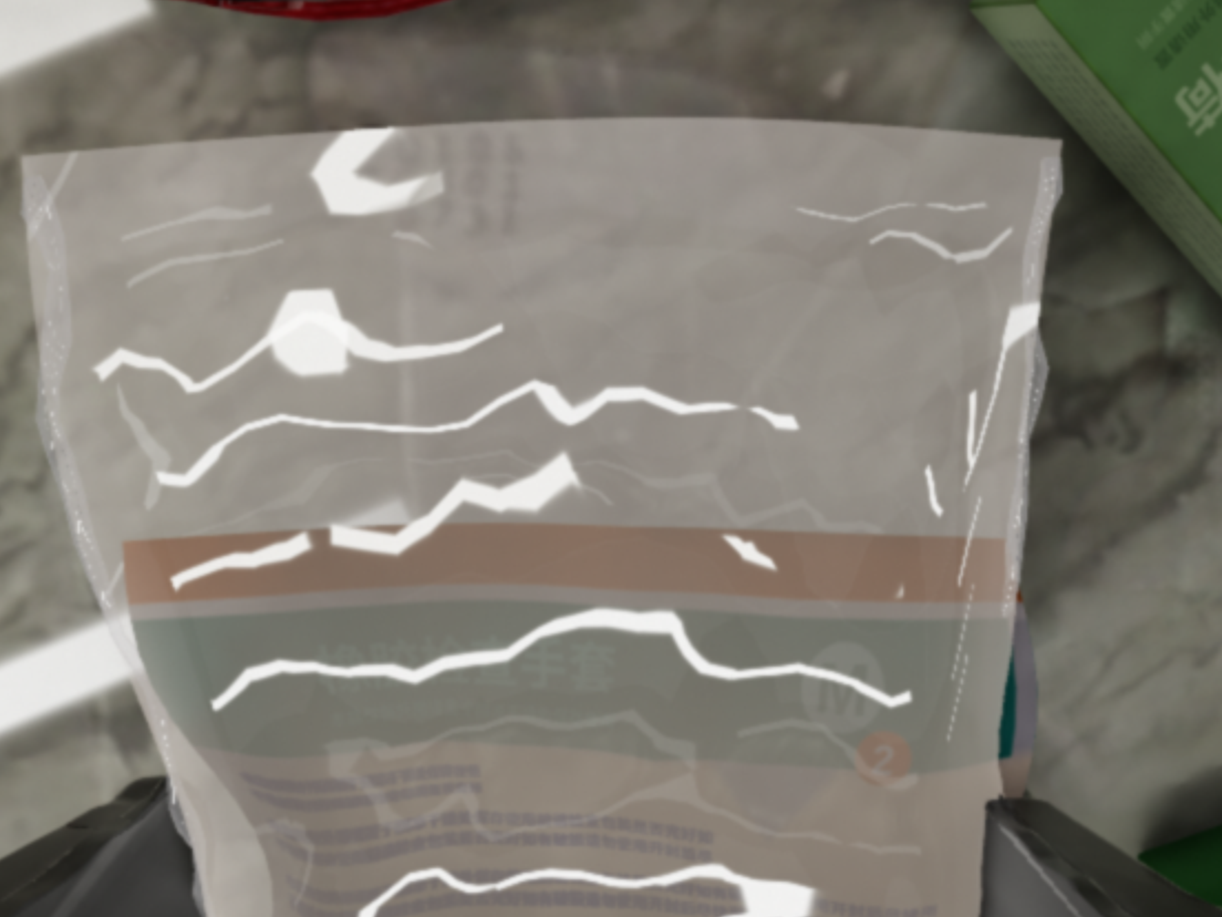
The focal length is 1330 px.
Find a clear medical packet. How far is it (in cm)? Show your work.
Location: (576, 625)
Edges: (93, 588), (1018, 588)
Size in the image = 1018 - 93 = 925 px
Real size: about 8.3 cm
Depth = focal length * real size / size in the image = 1330 * 8.3 / 925 = 11.9 cm
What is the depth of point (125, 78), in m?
0.14
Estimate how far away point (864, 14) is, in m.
0.15
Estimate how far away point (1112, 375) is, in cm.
17.3
